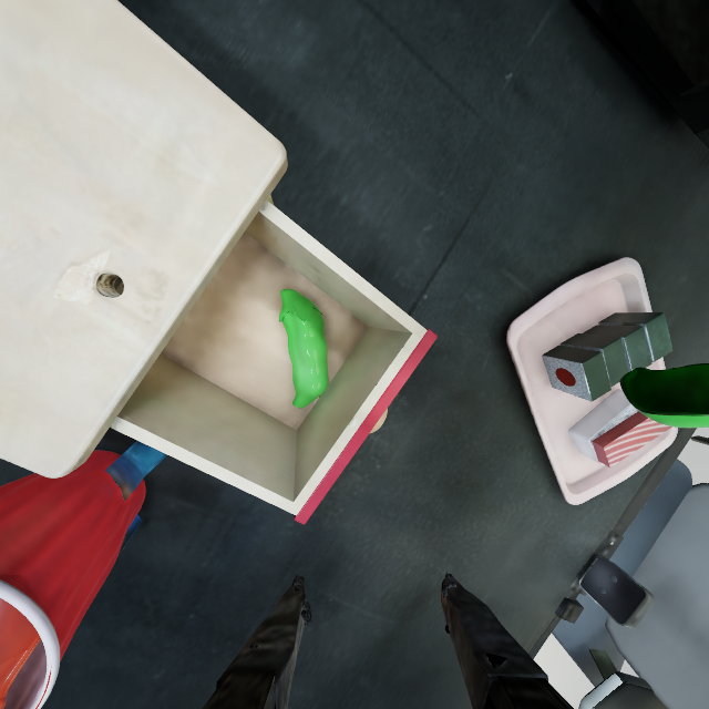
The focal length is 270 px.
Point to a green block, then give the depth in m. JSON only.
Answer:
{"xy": [585, 374], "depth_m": 0.222}

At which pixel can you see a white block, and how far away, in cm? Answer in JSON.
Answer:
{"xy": [622, 408], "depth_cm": 26.0}

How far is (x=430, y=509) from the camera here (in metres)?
0.265

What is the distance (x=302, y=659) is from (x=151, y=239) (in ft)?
1.249

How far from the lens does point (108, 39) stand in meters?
0.083

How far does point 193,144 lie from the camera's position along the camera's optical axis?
3.60 inches

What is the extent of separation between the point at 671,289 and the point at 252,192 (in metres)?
0.405

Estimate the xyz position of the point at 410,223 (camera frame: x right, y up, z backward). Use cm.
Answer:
(4.5, 10.6, -21.8)

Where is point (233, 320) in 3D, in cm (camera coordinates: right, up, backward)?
(-8.6, 2.4, -19.0)

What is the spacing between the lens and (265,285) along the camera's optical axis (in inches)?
7.50

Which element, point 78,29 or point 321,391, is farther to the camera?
point 321,391

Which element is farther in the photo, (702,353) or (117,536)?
(702,353)

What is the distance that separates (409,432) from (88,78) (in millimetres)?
263

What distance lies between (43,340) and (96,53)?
0.093m

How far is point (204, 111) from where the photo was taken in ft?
0.298

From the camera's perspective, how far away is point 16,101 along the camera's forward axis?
8.2cm

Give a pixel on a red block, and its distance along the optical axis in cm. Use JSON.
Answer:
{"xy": [623, 440], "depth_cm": 24.5}

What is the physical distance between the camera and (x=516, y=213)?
233mm

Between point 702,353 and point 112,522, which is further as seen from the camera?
point 702,353

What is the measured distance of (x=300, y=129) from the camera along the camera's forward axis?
7.60 inches
